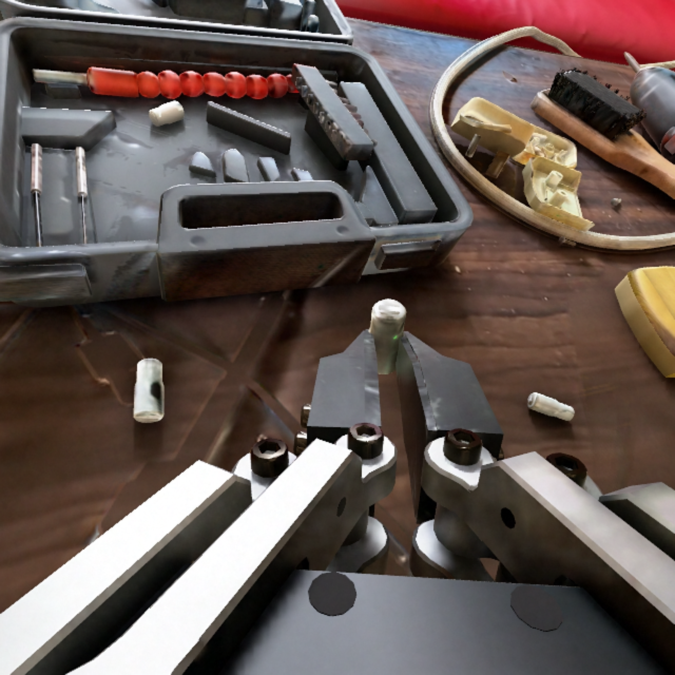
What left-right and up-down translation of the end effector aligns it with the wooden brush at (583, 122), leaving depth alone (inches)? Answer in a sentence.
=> Centering the claw on the wooden brush at (583, 122) means moving it 6.5 inches to the right and 2.8 inches up.
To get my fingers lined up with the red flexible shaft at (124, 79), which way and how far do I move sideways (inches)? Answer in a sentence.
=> The left-right offset of the red flexible shaft at (124, 79) with respect to the end effector is 5.4 inches to the left.
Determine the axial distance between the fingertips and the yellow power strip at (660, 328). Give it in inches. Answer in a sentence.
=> The axial distance from the jaws to the yellow power strip at (660, 328) is 4.1 inches.
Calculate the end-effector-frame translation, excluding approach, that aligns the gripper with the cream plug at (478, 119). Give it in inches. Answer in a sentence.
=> In the plane perpendicular to the gripper's axis, the tool must move to align with the cream plug at (478, 119) by 2.6 inches to the right and 2.7 inches up.
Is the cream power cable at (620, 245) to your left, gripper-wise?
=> no
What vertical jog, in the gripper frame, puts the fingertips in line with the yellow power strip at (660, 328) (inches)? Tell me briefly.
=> It's 1.4 inches down in the gripper's frame.
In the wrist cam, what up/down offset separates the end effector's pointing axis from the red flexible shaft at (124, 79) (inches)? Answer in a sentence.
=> In the wrist view, the vertical jog that puts the tool tip in line with the red flexible shaft at (124, 79) is 3.4 inches up.
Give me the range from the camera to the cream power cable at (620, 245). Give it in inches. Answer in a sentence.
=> From the viewpoint of this photo, the cream power cable at (620, 245) is 11.3 inches away.
